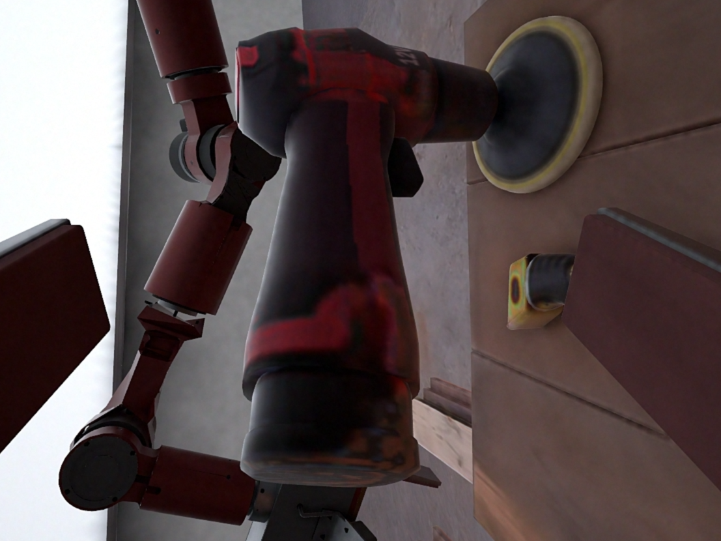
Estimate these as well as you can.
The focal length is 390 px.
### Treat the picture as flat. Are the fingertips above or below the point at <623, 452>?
Above.

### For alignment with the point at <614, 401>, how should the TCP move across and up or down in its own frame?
Right 13.2 centimeters, down 10.6 centimeters.

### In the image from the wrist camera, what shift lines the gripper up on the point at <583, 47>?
Right 12.1 centimeters, up 5.0 centimeters.

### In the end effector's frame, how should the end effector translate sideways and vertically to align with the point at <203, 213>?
Left 12.2 centimeters, down 8.2 centimeters.

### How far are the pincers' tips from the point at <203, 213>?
31.8 centimeters.

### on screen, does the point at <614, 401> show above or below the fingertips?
Below.

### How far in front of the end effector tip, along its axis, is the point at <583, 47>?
14.4 centimeters.

